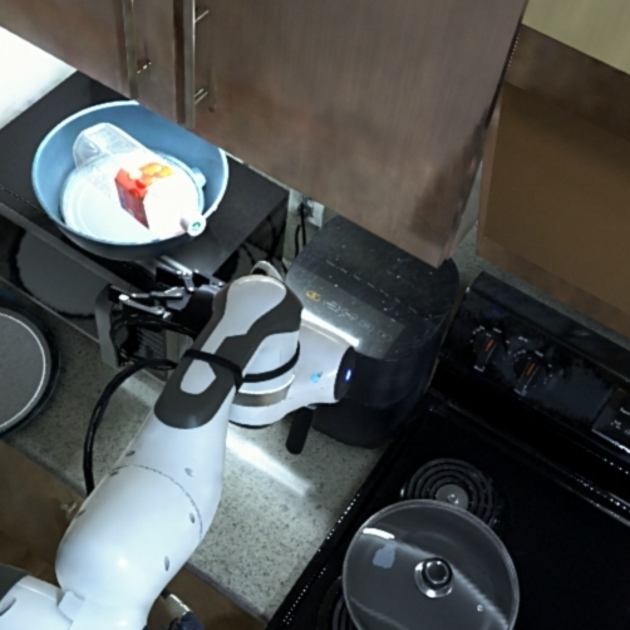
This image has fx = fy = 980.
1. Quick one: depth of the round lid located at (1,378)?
5.7 feet
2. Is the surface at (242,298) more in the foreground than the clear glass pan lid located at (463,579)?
Yes
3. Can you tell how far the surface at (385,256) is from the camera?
5.2 feet
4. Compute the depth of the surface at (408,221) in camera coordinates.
3.9 feet
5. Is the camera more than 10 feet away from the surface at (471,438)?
No
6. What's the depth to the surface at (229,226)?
5.3 feet
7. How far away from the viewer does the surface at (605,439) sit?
5.0 feet
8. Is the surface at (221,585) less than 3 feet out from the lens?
No
